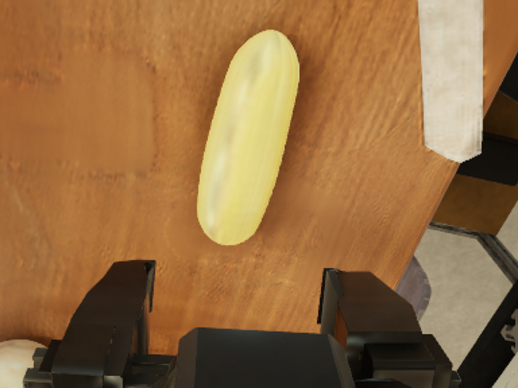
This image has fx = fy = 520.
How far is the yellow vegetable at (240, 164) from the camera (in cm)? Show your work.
Actual size ≈ 8.7 cm
Edge pixels: (221, 243), (274, 31)
Size in pixels = √((274 − 221)² + (243 − 31)²) = 219 px
Distance from the camera = focal length × actual size / size in pixels = 520 × 8.7 / 219 = 20.7 cm
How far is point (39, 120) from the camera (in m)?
0.225
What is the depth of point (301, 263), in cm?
25.7
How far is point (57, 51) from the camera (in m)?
0.211
